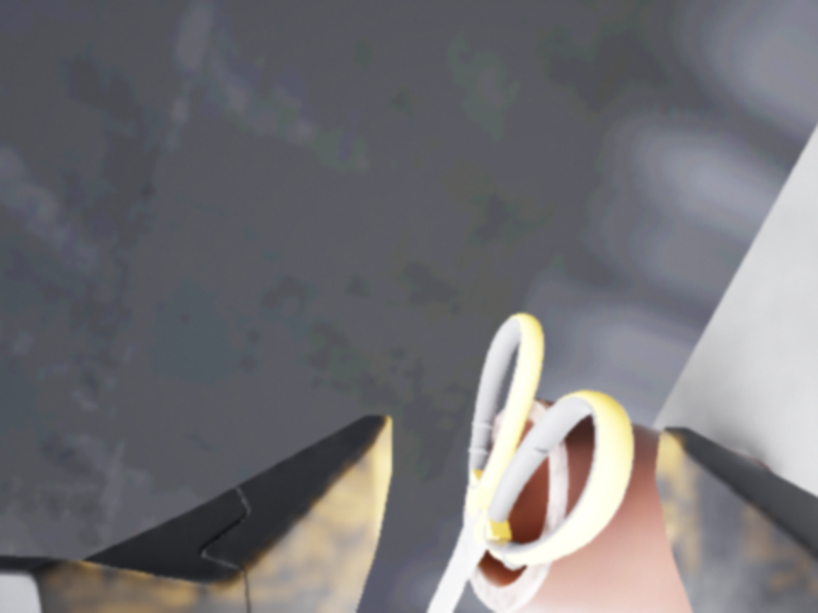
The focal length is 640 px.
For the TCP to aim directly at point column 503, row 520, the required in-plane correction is zero centimetres to the left and nine centimetres down.
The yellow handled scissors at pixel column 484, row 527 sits fourteen centimetres from the gripper's fingertips.
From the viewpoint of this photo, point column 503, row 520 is twenty-four centimetres away.
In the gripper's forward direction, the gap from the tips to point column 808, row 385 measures sixteen centimetres.
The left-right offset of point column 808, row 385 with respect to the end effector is thirteen centimetres to the right.
